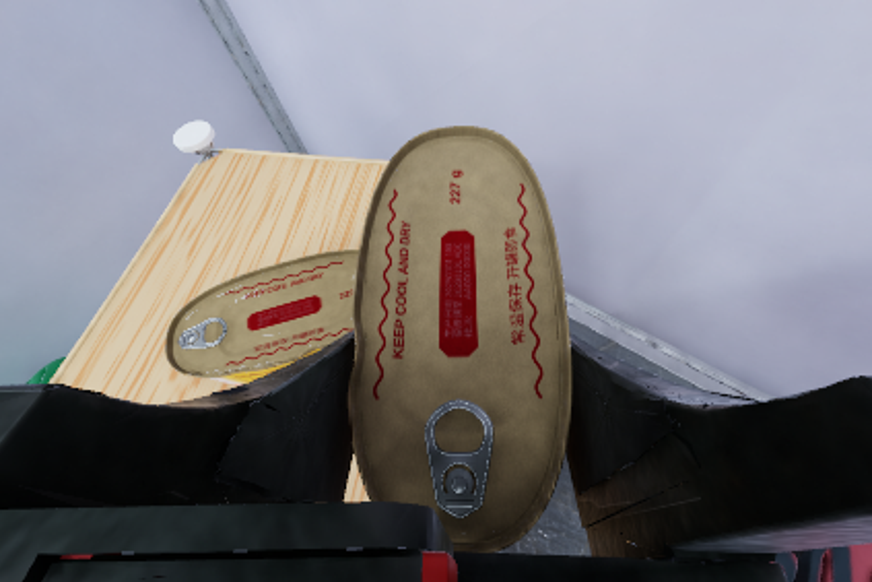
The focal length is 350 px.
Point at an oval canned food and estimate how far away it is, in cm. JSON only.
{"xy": [440, 347], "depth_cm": 11.8}
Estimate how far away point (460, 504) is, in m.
0.097
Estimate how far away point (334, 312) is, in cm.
22.7
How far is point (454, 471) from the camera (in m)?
0.101
